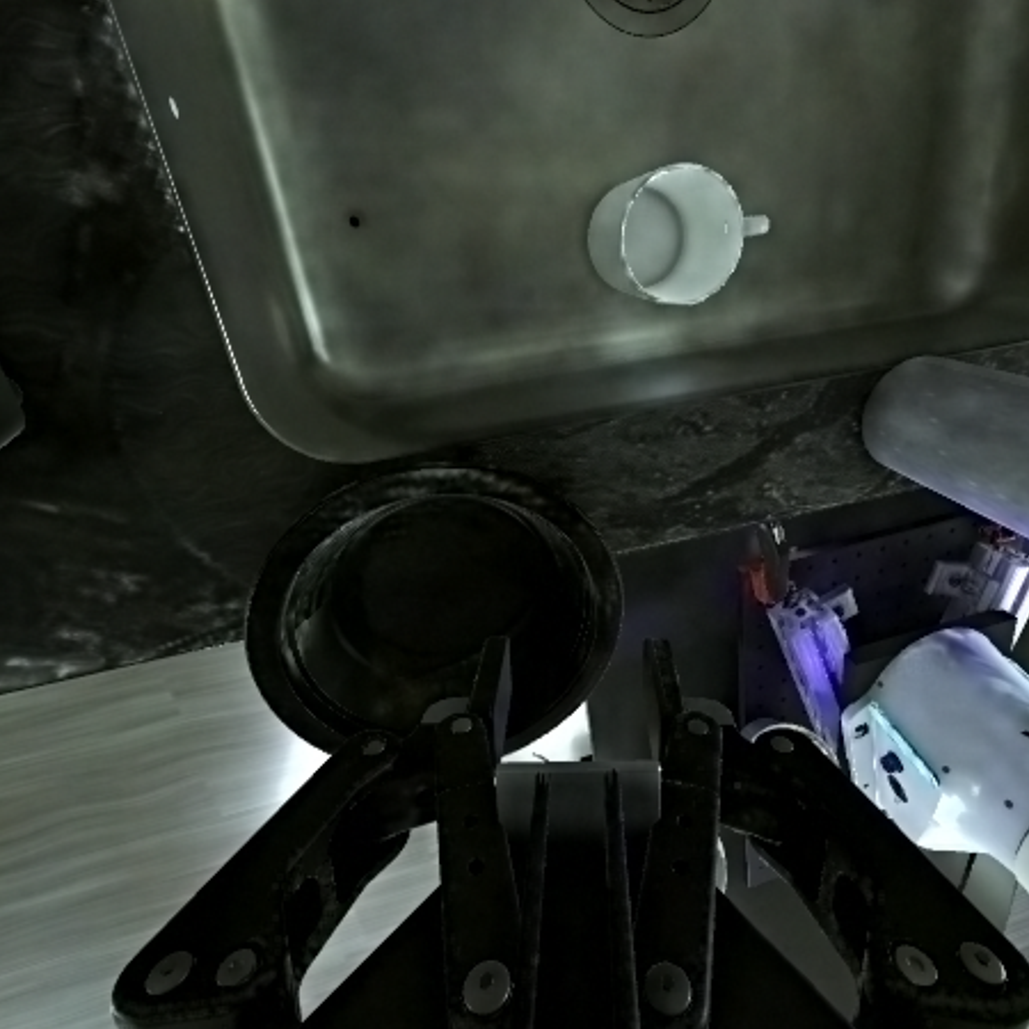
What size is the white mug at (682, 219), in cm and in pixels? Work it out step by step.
Real size ≈ 8.8 cm
Opposite edges: (619, 290), (721, 176)
Size in pixels = sqrt((721 - 619)^2 + (290 - 176)^2) = 153 px
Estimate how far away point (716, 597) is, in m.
0.522
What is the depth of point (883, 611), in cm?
56.1
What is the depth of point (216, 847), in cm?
138.5
